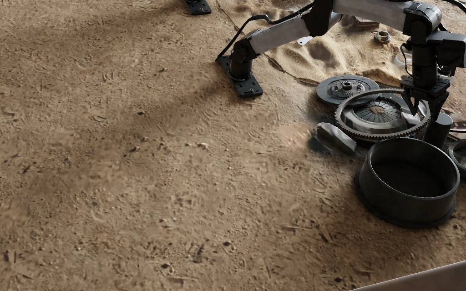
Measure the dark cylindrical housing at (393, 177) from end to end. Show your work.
Real size ~ 23.8 cm
Endpoints: (359, 166), (455, 198)
Size in pixels = sqrt((455 - 359)**2 + (198 - 166)**2) = 101 px
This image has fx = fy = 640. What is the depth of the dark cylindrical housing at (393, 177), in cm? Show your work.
Distance = focal length * real size / size in pixels = 640 * 23.8 / 101 = 150.8 cm
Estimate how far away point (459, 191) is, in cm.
159.3
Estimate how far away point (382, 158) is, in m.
1.629
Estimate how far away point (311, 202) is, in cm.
151.6
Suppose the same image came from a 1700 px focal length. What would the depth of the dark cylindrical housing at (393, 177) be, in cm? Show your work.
Distance = focal length * real size / size in pixels = 1700 * 23.8 / 101 = 400.6 cm
